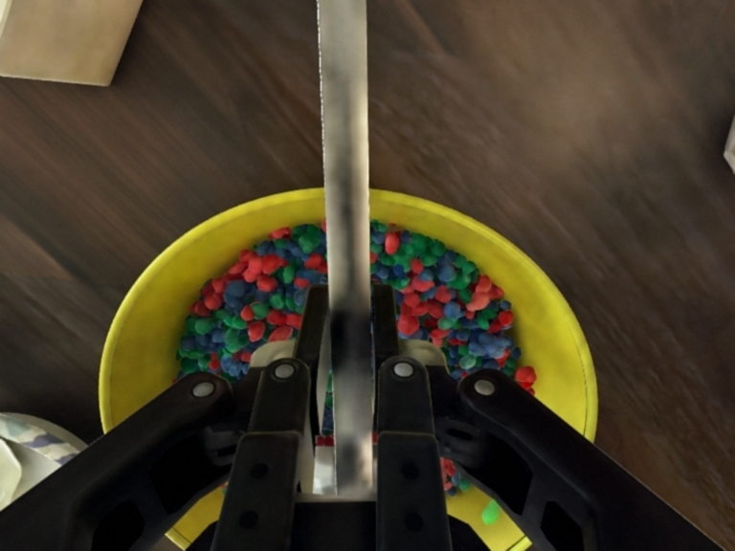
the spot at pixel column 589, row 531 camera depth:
8.0 cm
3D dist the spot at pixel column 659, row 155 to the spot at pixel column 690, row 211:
3.0 cm
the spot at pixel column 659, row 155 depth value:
19.2 cm
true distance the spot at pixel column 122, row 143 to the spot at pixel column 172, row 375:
10.2 cm
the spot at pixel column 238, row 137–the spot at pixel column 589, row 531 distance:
18.0 cm
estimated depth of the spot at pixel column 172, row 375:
18.7 cm
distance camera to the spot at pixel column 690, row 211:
20.0 cm
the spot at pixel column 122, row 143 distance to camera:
19.6 cm
